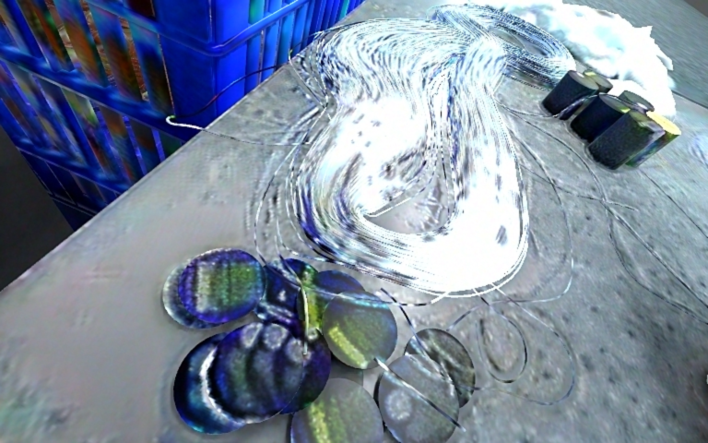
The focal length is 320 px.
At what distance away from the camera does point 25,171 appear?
17.6 centimetres

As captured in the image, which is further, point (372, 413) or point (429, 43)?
point (429, 43)

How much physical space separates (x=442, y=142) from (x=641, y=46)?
0.458 metres

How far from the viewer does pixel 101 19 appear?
21.1 cm

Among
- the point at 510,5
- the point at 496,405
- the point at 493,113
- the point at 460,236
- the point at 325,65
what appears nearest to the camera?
the point at 496,405

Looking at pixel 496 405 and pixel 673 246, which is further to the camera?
pixel 673 246

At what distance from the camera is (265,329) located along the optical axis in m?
0.122

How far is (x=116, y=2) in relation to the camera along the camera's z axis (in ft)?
0.656

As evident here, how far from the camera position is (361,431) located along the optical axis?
113mm

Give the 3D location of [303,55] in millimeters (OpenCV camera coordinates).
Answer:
(-42, -138, 268)

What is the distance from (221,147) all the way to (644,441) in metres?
0.253

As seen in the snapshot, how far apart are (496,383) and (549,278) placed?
0.082 meters

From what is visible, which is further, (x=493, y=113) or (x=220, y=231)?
(x=493, y=113)

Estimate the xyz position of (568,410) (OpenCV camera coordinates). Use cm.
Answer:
(9.7, 8.5, 14.5)

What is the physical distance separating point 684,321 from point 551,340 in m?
0.112

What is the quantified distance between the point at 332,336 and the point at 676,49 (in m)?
1.113

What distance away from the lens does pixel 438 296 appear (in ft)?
0.532

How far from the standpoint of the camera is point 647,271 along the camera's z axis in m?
0.222

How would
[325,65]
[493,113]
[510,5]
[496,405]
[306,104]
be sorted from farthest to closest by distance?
[510,5], [493,113], [325,65], [306,104], [496,405]

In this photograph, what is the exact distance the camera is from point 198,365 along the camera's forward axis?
11.4cm

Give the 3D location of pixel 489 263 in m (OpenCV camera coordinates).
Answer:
(0.074, 0.023, 0.176)

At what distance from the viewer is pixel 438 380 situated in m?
0.131
